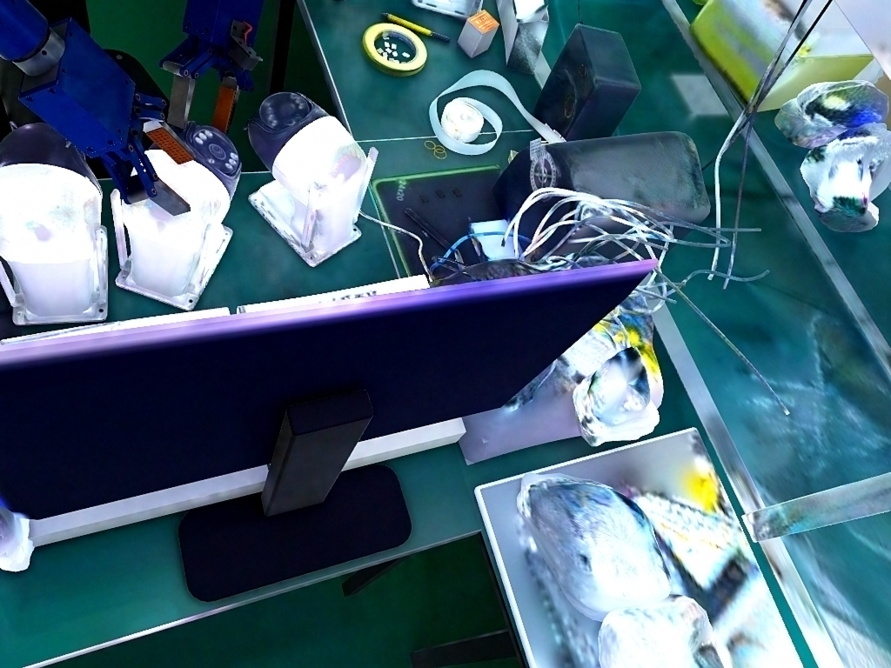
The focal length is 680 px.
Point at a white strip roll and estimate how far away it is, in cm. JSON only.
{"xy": [468, 127], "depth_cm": 115.8}
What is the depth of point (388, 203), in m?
1.056
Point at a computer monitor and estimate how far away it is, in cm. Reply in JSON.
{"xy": [229, 371], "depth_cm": 49.2}
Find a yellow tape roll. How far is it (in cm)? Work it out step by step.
Location: (412, 64)
Edge pixels: (362, 39), (425, 60)
Apparent size = sqrt((425 - 362)^2 + (60 - 39)^2) = 66 px
True size: about 11.7 cm
Distance from the camera = focal length * true size / apparent size = 680 * 11.7 / 66 = 120.5 cm
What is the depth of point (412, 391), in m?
0.661
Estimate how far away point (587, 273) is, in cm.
58.1
